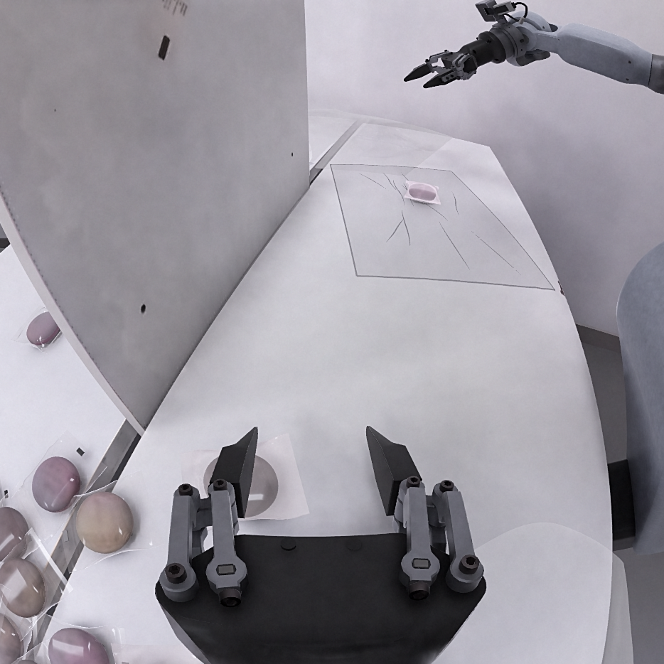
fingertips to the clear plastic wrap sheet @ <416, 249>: Right: 141 millimeters, up: 102 millimeters and forward: 256 millimeters
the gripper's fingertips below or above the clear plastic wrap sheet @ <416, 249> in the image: Below
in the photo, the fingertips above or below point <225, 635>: Above
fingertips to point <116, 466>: Left: 160 millimeters, down: 68 millimeters and forward: 43 millimeters
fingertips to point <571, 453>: Right: 228 millimeters, down: 55 millimeters and forward: 22 millimeters
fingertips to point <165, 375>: Left: 117 millimeters, up: 0 millimeters and forward: 82 millimeters
